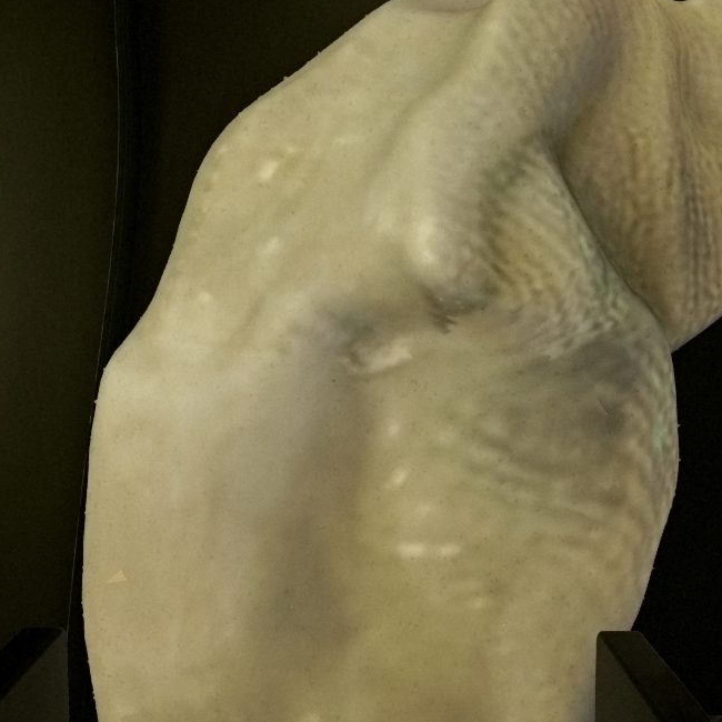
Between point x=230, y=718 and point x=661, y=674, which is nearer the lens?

point x=661, y=674

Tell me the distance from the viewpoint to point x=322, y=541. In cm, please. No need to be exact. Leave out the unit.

22

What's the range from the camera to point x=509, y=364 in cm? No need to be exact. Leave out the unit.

19

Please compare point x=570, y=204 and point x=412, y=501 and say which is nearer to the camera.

point x=570, y=204

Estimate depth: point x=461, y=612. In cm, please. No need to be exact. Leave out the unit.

21

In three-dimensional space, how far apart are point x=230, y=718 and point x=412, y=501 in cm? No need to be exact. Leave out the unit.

6

